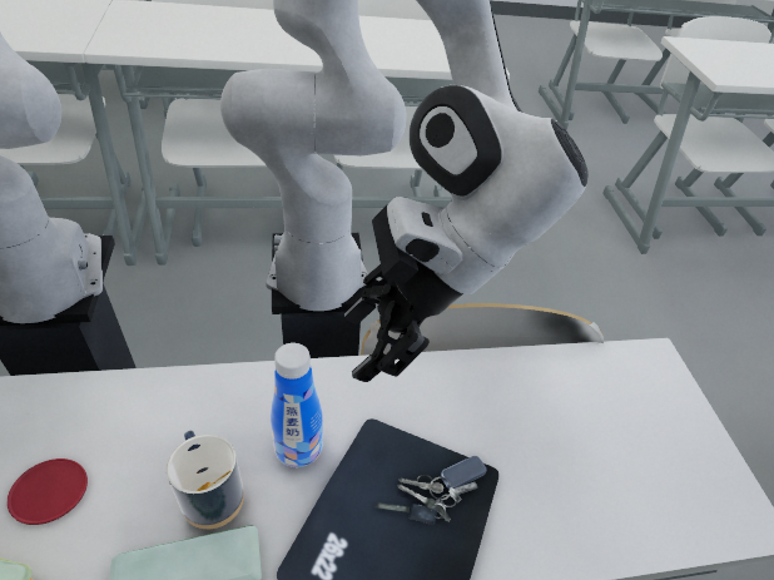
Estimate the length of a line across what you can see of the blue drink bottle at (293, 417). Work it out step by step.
Physical size ≈ 6.7 cm
Edge pixels: (270, 417), (322, 417)
Size in pixels = 322 − 270 = 52 px
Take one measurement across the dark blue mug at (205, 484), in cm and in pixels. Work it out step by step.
Physical size ≈ 12.5 cm
Edge pixels: (194, 431), (215, 528)
Size in pixels = √((215 − 194)² + (528 − 431)²) = 99 px
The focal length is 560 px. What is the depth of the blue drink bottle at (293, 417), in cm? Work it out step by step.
Depth = focal length × physical size ÷ size in pixels = 560 × 6.7 ÷ 52 = 72.2 cm
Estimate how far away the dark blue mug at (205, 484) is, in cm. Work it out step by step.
Depth = focal length × physical size ÷ size in pixels = 560 × 12.5 ÷ 99 = 70.7 cm
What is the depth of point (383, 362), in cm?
60.5
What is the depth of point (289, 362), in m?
0.654
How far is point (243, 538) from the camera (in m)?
0.682
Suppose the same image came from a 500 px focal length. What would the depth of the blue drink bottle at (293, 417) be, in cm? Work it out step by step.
Depth = focal length × physical size ÷ size in pixels = 500 × 6.7 ÷ 52 = 64.4 cm
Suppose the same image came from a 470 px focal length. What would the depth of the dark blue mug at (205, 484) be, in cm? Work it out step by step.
Depth = focal length × physical size ÷ size in pixels = 470 × 12.5 ÷ 99 = 59.3 cm
